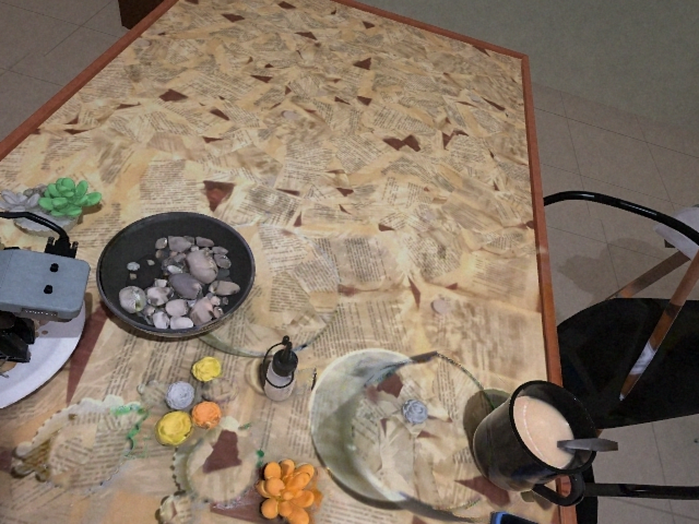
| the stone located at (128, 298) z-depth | 46 centimeters |
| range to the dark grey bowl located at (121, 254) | 50 centimeters |
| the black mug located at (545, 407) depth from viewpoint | 46 centimeters |
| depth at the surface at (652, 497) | 53 centimeters |
